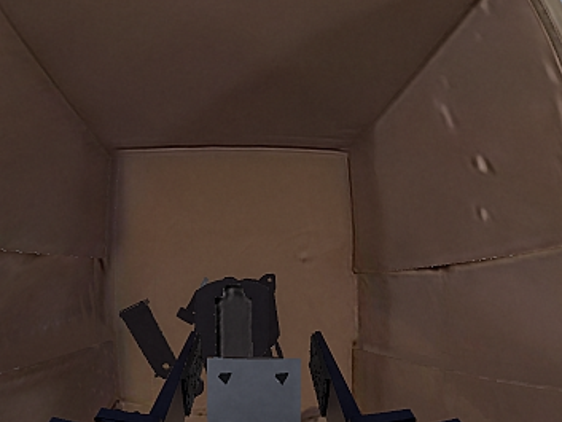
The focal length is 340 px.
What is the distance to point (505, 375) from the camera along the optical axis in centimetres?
14.8

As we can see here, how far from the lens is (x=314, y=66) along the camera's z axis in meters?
0.23

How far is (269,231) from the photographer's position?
1.210 feet

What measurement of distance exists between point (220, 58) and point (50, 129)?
0.14 m

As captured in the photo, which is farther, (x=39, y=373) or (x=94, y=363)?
(x=94, y=363)

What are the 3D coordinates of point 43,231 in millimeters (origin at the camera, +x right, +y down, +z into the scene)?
(-173, 14, 206)

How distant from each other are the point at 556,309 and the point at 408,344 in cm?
16.0

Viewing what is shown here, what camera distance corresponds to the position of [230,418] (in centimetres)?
8.5

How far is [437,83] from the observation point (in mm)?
208

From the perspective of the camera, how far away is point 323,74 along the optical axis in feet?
0.79

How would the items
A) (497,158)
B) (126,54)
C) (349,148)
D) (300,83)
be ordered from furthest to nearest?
1. (349,148)
2. (300,83)
3. (126,54)
4. (497,158)

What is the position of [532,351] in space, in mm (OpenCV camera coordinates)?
(131, 70, 132)

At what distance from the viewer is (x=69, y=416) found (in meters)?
0.20

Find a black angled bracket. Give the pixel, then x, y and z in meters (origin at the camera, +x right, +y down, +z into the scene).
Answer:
(161, 354), at (-0.123, 0.149, 0.317)

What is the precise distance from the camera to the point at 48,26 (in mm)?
155

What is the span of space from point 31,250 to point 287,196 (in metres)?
0.27

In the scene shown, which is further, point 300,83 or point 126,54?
point 300,83

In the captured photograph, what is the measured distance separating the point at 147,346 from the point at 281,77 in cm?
28.6
